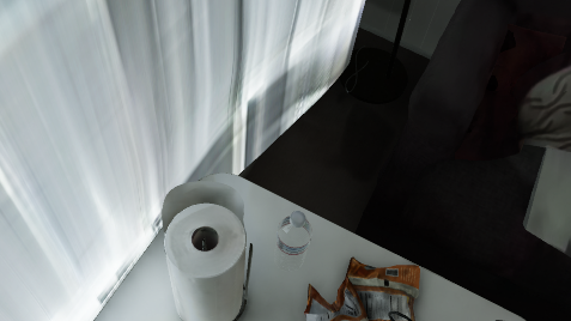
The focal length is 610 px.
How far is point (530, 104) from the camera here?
172.2cm

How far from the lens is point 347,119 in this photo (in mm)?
2357

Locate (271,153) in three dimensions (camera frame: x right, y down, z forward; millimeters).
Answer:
(-53, -24, 2244)

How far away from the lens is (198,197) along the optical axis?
102.8 centimetres

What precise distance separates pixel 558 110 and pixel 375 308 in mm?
931

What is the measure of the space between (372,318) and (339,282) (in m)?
0.099

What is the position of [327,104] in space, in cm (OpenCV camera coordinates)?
(16.6, -22.0, 238.5)

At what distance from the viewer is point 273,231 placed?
126.2cm

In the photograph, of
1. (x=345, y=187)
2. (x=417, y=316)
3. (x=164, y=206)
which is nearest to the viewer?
(x=164, y=206)

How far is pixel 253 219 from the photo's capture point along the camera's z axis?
1.273m

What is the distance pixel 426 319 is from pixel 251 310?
344 millimetres

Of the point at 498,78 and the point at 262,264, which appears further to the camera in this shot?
the point at 498,78

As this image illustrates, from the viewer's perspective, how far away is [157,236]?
123.6cm

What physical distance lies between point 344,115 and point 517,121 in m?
0.762

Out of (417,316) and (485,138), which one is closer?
(417,316)

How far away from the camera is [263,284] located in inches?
47.28

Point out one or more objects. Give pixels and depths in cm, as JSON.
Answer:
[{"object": "water bottle", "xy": [287, 242], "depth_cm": 109.2}, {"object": "white paper towel roll", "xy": [202, 307], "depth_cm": 101.6}, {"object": "snack bag", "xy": [352, 319], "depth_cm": 111.8}]

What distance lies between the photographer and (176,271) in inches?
36.17
